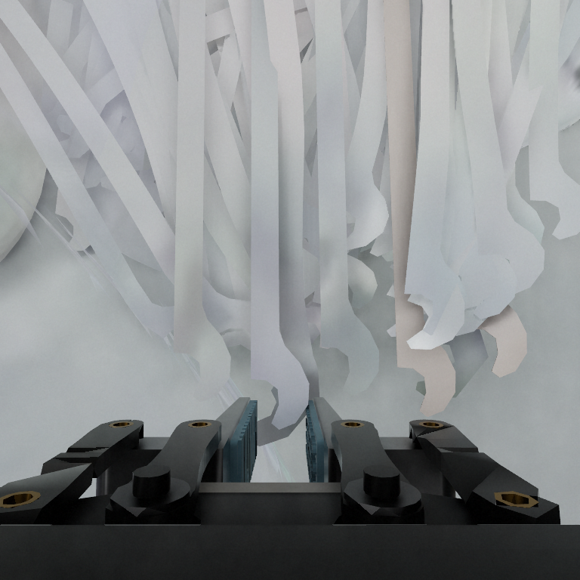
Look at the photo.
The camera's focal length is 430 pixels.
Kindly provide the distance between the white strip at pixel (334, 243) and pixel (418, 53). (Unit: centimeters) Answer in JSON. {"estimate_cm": 9.3}
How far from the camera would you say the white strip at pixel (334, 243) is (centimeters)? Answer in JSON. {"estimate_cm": 17.6}
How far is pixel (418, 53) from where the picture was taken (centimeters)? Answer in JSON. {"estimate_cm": 18.7}
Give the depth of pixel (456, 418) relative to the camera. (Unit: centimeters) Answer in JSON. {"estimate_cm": 25.8}
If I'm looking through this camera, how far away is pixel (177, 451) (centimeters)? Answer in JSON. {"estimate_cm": 8.8}
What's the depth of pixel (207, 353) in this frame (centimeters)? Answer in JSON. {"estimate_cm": 17.1}
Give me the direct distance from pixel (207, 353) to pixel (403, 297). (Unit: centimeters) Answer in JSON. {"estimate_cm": 8.2}
